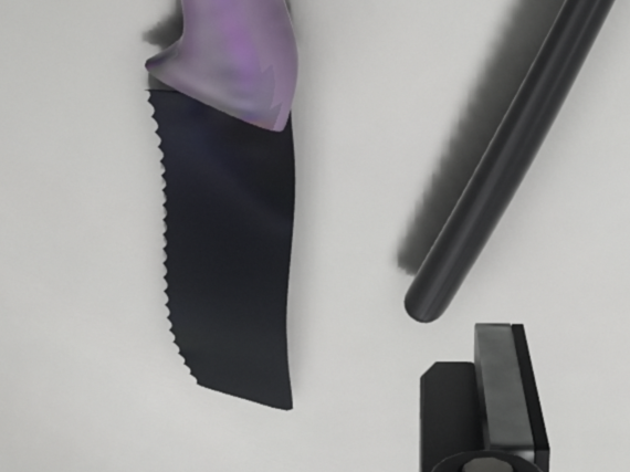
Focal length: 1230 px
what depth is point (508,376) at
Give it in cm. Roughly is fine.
14 centimeters

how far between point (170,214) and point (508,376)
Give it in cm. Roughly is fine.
21 centimeters

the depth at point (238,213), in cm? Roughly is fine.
33 centimeters

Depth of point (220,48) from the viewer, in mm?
273 millimeters

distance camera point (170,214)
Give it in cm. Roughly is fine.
34 centimeters

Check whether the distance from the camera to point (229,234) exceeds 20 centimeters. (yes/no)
yes

